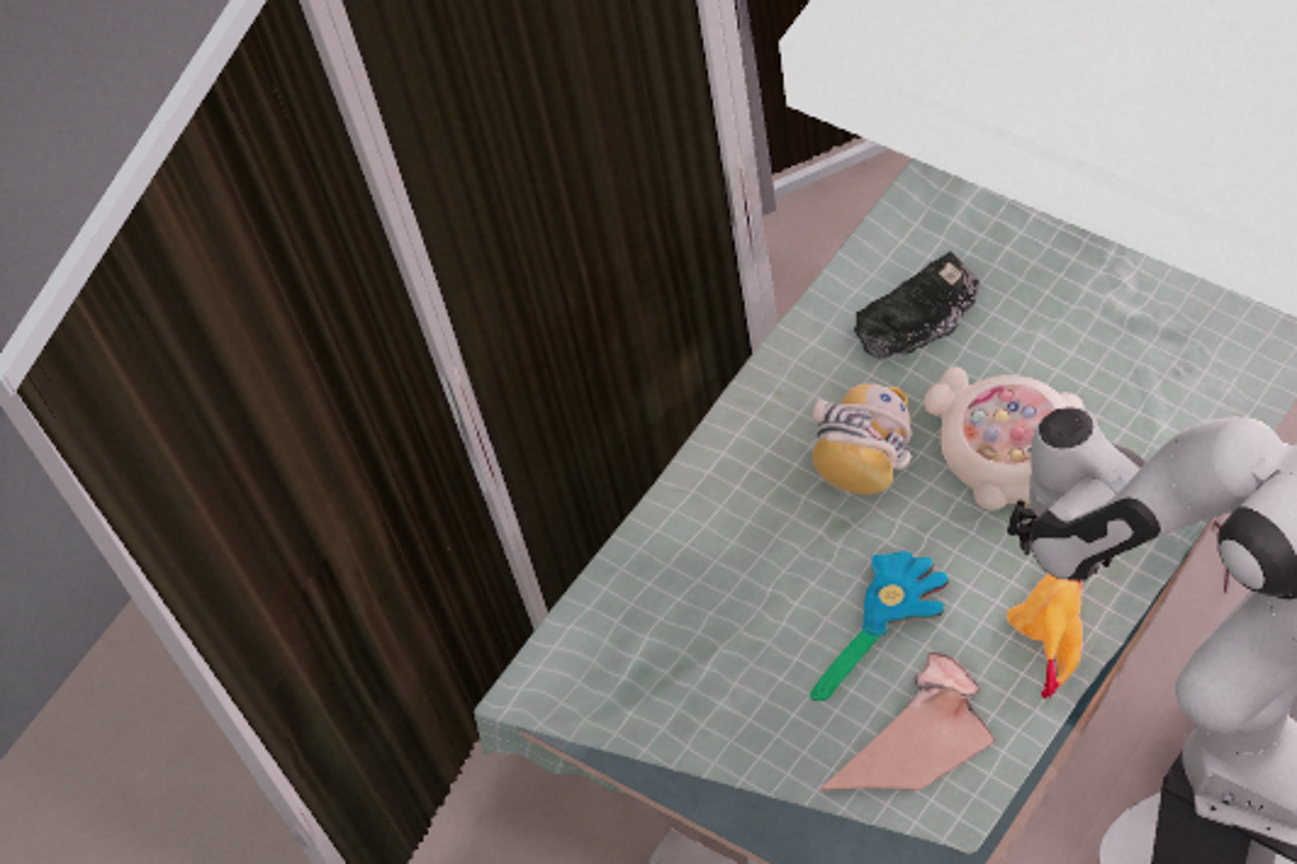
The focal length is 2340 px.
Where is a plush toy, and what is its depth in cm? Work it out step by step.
Pixel: (850, 453)
Edges: (862, 384), (862, 494)
Apparent span = 494 - 384 = 110 px
Physical span ≈ 16.2 cm
Depth = focal length * physical span / apparent span = 2340 * 16.2 / 110 = 344.6 cm
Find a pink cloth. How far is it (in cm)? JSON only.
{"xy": [911, 750], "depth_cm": 323.1}
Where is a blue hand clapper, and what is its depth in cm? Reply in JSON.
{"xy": [884, 599], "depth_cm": 334.6}
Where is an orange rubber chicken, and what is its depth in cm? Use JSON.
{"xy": [1062, 604], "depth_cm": 327.2}
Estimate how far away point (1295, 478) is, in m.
2.58
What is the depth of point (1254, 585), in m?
2.58
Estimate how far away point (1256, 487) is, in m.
2.63
